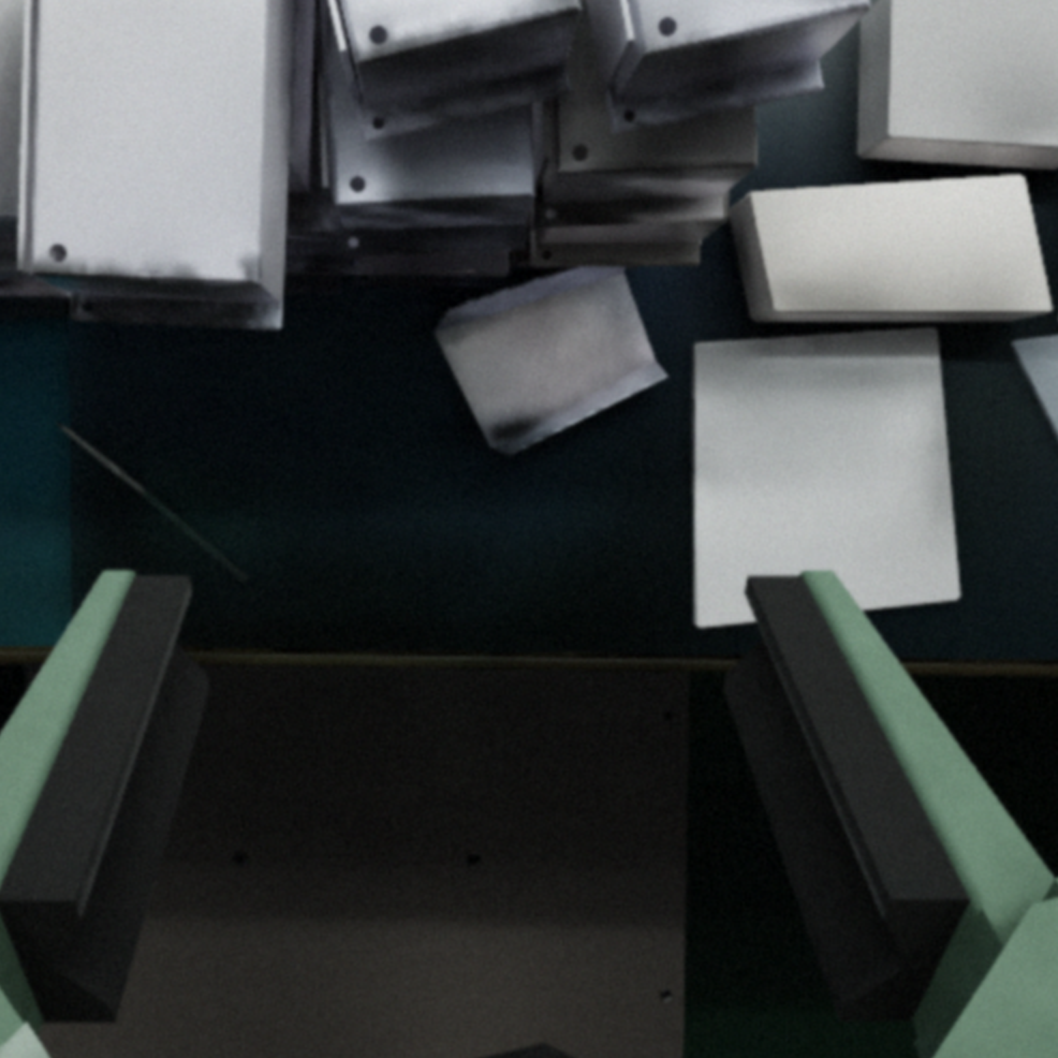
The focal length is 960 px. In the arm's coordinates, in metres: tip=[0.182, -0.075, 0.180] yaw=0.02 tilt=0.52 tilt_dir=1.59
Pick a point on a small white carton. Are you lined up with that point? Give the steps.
Small white carton: at (936, 65)
Spot straight below the gripper: (451, 489)
Gap right in the picture ~ 0.171 m
Gap up in the picture ~ 0.151 m
Picture right, in the arm's axes = (cos(yaw), sin(yaw)) = (cos(0.02), sin(0.02)) = (1.000, 0.020)
Picture up, in the arm's axes = (-sin(yaw), cos(yaw)) = (-0.020, 1.000)
Move = gap right * picture right + gap up * picture up = 0.171 * (1.000, 0.020) + 0.151 * (-0.020, 1.000) = (0.168, 0.154) m
Target = tip + move = (0.182, -0.075) + (0.168, 0.154) = (0.350, 0.079) m
Length of the move = sqrt(0.168**2 + 0.154**2) = 0.228 m
Lined up (within 0.02 m)? 0.228 >= 0.02, so no
